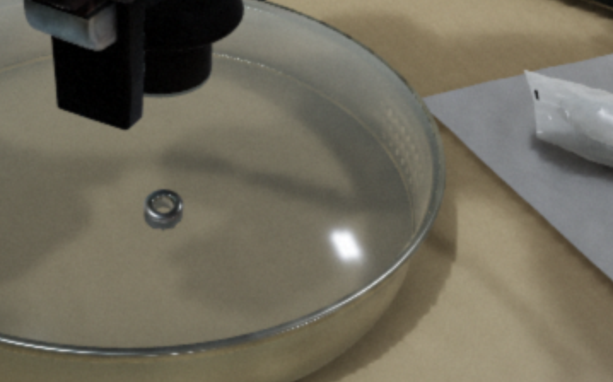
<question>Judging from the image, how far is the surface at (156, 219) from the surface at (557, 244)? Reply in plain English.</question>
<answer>It comes to 16.2 centimetres.</answer>
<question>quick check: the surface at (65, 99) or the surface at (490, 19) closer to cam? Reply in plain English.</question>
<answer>The surface at (65, 99) sits closer.</answer>
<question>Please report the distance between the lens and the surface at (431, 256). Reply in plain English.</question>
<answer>Maybe 28.0 centimetres.</answer>
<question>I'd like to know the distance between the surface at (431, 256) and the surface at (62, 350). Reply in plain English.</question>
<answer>About 13.8 centimetres.</answer>
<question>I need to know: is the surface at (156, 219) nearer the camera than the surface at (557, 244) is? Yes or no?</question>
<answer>yes</answer>
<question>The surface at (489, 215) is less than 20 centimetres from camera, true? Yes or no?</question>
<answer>no</answer>
